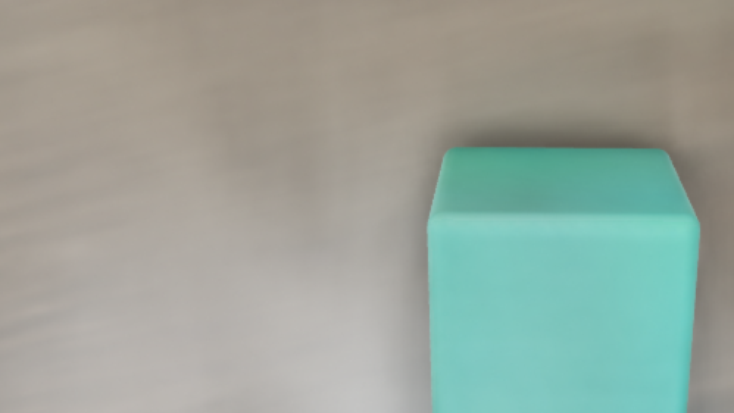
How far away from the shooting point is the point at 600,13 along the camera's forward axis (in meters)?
0.138

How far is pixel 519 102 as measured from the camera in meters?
0.143

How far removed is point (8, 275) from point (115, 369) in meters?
0.020

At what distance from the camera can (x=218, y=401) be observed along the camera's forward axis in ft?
0.535

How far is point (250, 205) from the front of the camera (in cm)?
15.2

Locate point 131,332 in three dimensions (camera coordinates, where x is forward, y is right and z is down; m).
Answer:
(0.161, -0.034, 0.018)

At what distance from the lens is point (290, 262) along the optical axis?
0.154 meters

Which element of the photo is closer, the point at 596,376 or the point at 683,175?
the point at 596,376

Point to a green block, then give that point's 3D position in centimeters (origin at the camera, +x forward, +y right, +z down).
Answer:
[537,346], at (12.1, 1.9, 1.6)

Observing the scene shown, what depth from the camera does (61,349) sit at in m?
0.164

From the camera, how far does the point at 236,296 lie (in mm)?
157

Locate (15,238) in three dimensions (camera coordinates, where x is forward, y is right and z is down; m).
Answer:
(0.159, -0.048, 0.005)

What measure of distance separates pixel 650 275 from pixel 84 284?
0.083 meters

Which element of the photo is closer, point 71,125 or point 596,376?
point 596,376

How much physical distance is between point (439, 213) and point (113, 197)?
5.5 cm

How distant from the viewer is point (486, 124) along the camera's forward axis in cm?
14.4
